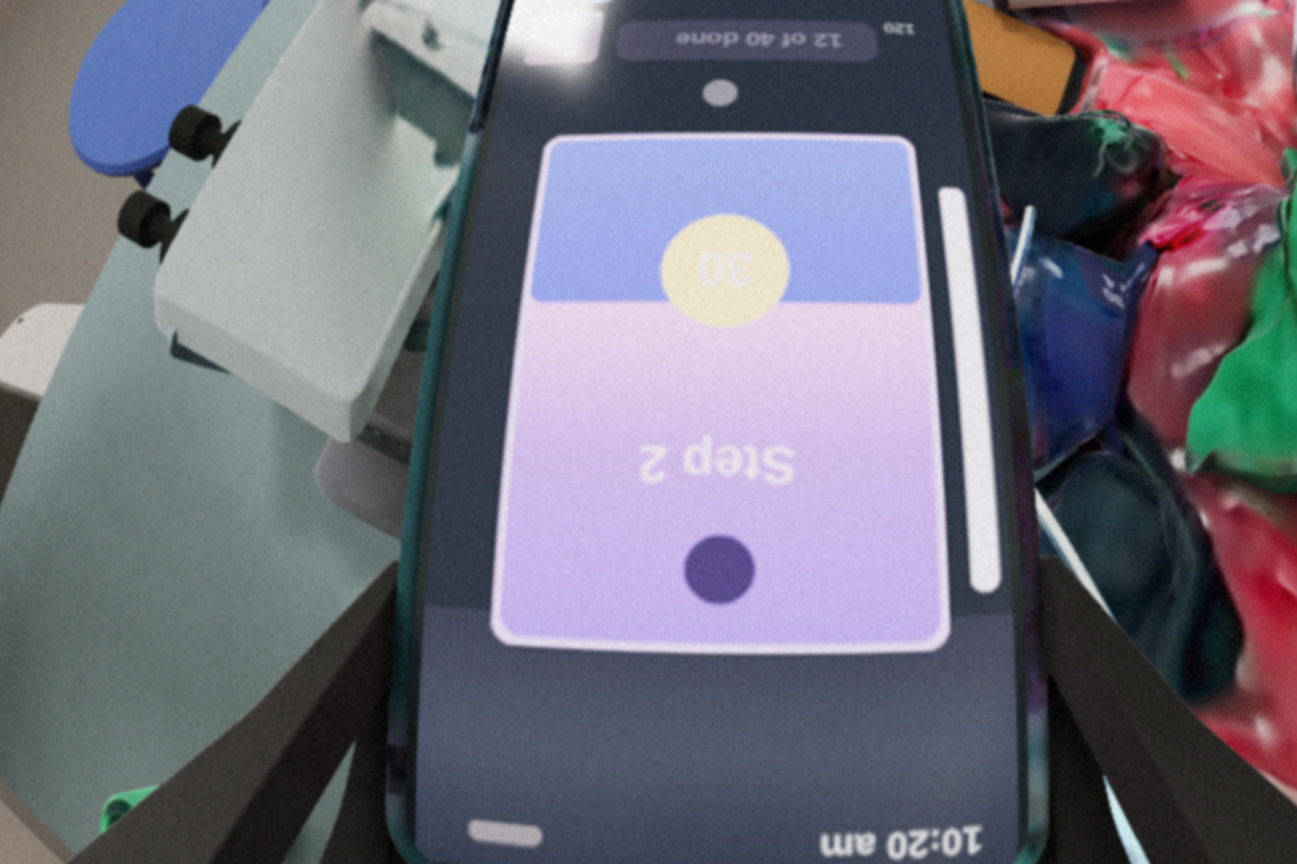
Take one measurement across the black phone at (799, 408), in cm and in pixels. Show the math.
Physical size ~ 8.0 cm
Opposite edges: (418, 408), (1026, 408)
Apparent size = 1026 - 418 = 608 px
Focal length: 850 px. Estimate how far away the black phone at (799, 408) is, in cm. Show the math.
Depth = focal length * physical size / apparent size = 850 * 8.0 / 608 = 11.2 cm
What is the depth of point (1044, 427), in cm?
30.4
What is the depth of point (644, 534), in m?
0.100
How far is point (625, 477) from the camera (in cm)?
10.3
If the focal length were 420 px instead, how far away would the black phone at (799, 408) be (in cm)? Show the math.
Depth = focal length * physical size / apparent size = 420 * 8.0 / 608 = 5.5 cm
